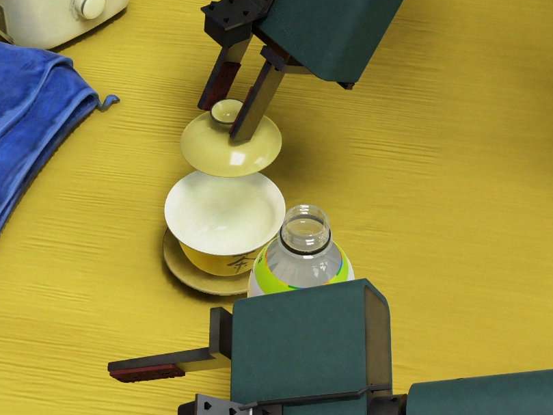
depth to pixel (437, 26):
110.5 centimetres.
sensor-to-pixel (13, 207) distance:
92.5 centimetres.
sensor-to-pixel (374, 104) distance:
102.9 centimetres.
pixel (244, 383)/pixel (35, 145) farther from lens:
Pixel (35, 145).
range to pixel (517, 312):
87.9 centimetres.
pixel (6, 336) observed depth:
85.0 centimetres.
